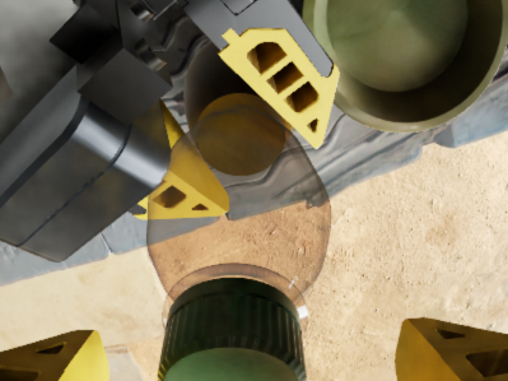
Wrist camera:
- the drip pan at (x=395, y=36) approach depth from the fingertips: 20.7 cm.
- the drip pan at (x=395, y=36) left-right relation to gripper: Right.
